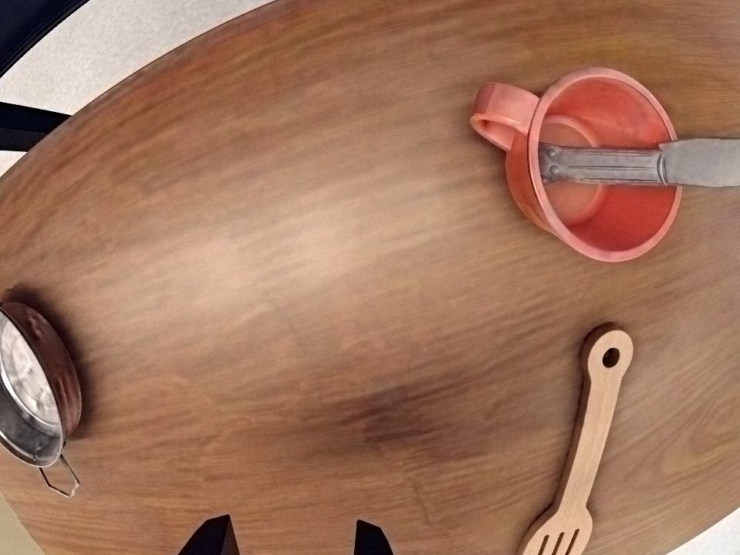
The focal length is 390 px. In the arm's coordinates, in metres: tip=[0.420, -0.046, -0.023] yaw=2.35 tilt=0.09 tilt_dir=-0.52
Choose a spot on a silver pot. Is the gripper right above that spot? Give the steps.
Silver pot: pixel (20, 354)
Going straight down, the gripper lands at: (320, 451)
Error right in the image: about -0.184 m
Error up in the image: about 0.034 m
Image right, in the arm's axes = (cos(yaw), sin(yaw)) = (cos(2.35), sin(2.35)) = (-0.703, 0.711)
Image up, in the arm's axes = (-sin(yaw), cos(yaw)) = (-0.711, -0.703)
Move = error right * image right + error up * image up = -0.184 * (-0.703, 0.711) + 0.034 * (-0.711, -0.703) = (0.105, -0.155) m
Goal = tip + move = (0.420, -0.046) + (0.105, -0.155) = (0.525, -0.201) m
Length of the move = sqrt(0.105^2 + (-0.155)^2) = 0.187 m
Lined up (within 0.02 m)? 0.187 >= 0.02, so no
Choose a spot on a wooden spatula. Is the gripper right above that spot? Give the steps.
Wooden spatula: pixel (564, 543)
Going straight down, the gripper lands at: (320, 451)
Error right in the image: about 0.136 m
Error up in the image: about -0.066 m
Image right, in the arm's axes = (cos(yaw), sin(yaw)) = (cos(2.35), sin(2.35)) = (-0.703, 0.711)
Image up, in the arm's axes = (-sin(yaw), cos(yaw)) = (-0.711, -0.703)
Move = error right * image right + error up * image up = 0.136 * (-0.703, 0.711) + (-0.066) * (-0.711, -0.703) = (-0.049, 0.143) m
Goal = tip + move = (0.420, -0.046) + (-0.049, 0.143) = (0.371, 0.097) m
Length of the move = sqrt((-0.049)^2 + 0.143^2) = 0.151 m
Lined up (within 0.02 m)? 0.151 >= 0.02, so no
